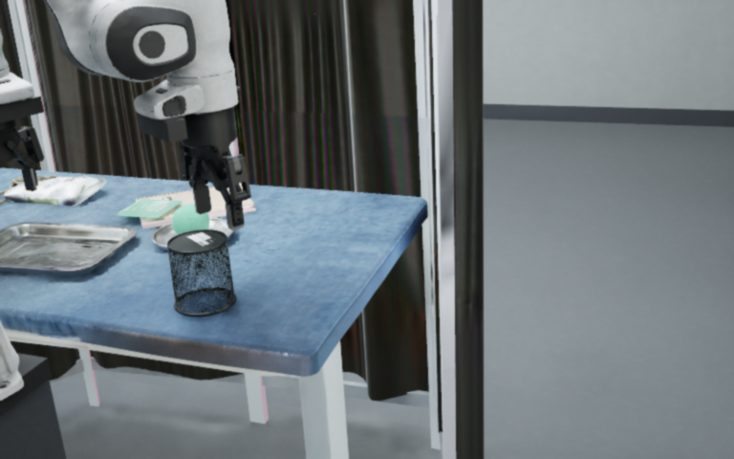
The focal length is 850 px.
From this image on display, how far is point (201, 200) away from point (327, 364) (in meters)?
0.38

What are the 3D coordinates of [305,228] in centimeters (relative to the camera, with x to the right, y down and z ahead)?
(-10.6, -0.2, 146.2)

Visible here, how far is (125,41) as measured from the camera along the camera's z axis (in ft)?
3.24

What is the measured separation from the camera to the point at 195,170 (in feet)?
3.82

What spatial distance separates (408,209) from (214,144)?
498 mm

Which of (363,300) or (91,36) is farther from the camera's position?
(363,300)

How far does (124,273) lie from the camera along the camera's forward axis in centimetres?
132.0

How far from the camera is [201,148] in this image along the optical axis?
3.761 feet

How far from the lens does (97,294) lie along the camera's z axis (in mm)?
1257

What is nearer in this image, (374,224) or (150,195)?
(374,224)

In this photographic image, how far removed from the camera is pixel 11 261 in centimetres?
138.8

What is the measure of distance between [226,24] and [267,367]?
44.1 centimetres

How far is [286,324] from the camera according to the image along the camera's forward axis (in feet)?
3.73

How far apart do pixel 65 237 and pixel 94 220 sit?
8.6 cm

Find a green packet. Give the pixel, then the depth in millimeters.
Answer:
[147,205], 1555 millimeters

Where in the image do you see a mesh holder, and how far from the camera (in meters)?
[182, 244], 1.168 meters

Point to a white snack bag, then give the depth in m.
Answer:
[58,187], 1.646 m

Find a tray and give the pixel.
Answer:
[75, 246]

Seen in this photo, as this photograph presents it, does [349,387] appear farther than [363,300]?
Yes

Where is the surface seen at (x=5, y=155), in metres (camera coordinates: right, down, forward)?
(-0.580, -0.119, 1.362)

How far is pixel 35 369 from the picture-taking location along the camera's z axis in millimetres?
1017
